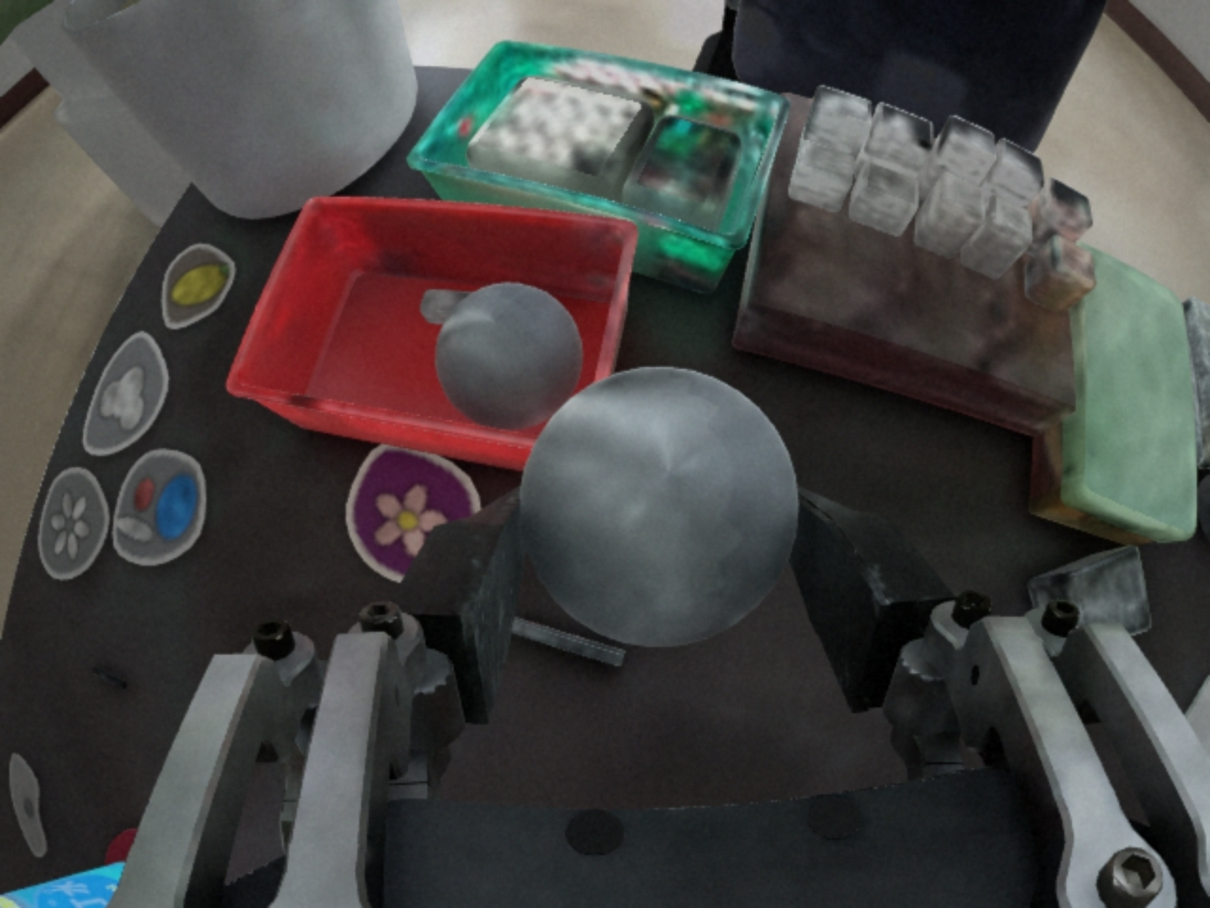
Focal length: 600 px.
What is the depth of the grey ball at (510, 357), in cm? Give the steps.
True size ≈ 5.2 cm
Endpoints: (434, 357), (581, 357)
Size in the image = 581 - 434 = 147 px
Distance from the camera = focal length × true size / size in the image = 600 × 5.2 / 147 = 21.2 cm
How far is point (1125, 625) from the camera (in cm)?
18.0
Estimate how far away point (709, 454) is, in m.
0.096
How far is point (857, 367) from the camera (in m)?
0.234
